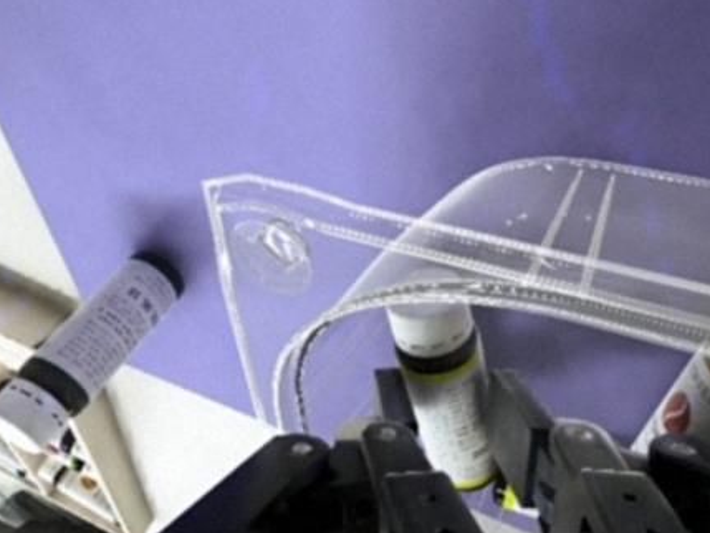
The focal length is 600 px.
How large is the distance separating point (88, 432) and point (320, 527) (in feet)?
0.87

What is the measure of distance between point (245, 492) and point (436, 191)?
0.09 metres

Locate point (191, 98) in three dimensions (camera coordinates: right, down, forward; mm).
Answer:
(-45, -44, 165)

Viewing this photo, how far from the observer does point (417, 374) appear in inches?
6.28

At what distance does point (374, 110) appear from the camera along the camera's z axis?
0.14 meters

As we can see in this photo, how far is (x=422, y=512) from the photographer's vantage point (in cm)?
9.0

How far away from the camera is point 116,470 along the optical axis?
38.3 cm

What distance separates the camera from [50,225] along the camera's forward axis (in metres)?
0.24

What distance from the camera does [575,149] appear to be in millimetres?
131

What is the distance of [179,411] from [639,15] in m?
0.28

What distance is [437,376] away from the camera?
0.16 meters

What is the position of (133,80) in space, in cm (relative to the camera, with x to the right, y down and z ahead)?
(-6.2, -5.0, 16.9)

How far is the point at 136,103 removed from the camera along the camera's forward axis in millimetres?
174
